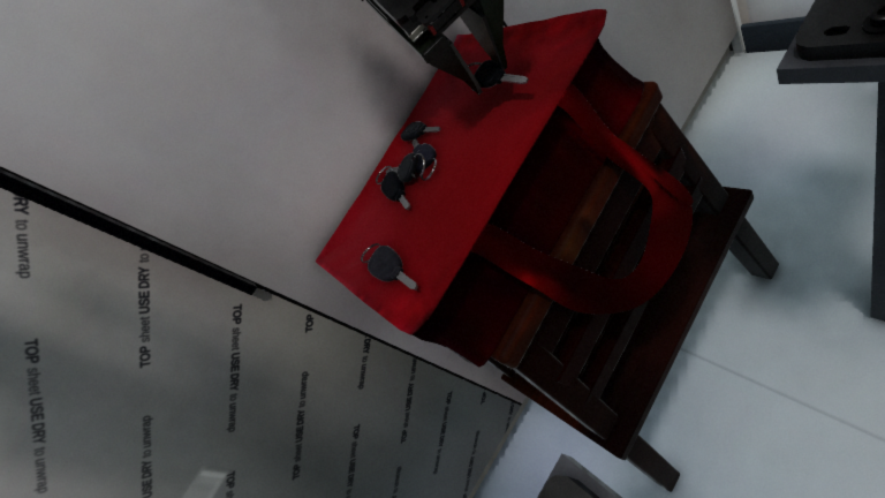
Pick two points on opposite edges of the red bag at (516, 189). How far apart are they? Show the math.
Actual size ~ 31.8 cm
Edges: (326, 270), (626, 143)
Size in the image = sqrt((626 - 326)**2 + (270 - 143)**2) = 326 px
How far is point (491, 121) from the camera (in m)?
0.396
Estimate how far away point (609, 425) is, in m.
0.508
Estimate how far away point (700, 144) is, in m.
0.908
